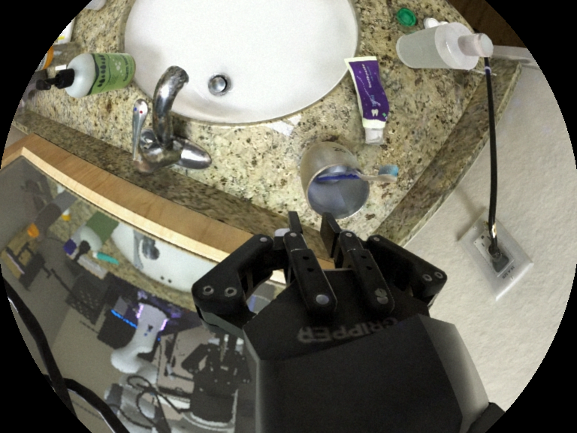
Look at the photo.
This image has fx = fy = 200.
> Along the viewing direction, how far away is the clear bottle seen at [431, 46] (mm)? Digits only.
127
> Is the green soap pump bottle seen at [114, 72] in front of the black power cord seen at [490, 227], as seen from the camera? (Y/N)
N
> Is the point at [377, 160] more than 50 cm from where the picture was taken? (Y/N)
N
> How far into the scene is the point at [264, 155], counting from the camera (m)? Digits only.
0.317
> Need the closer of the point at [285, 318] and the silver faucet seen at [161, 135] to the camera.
point at [285, 318]
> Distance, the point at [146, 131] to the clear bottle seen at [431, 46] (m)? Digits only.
0.438
